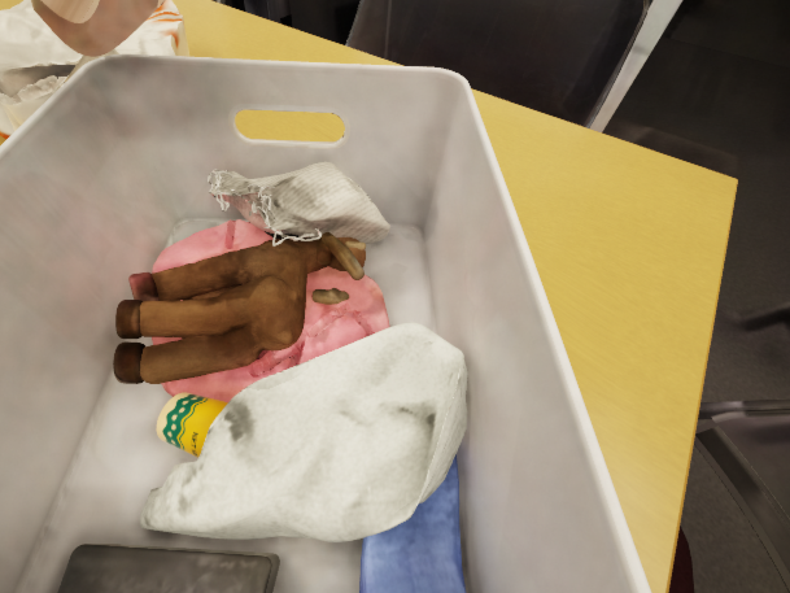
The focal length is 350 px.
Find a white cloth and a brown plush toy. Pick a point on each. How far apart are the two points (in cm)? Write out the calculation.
White cloth: pixel (339, 422), depth ≈ 23.5 cm
Brown plush toy: pixel (249, 295), depth ≈ 25.5 cm
Difference across the image ≈ 10.8 cm
Depth difference = 25.5 - 23.5 = 2.0 cm
Total distance = √(difference across the image² + depth difference²) = √(10.8² + 2.0²) = 11.0 cm
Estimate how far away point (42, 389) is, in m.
0.227
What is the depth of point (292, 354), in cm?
28.9
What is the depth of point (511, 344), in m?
0.176
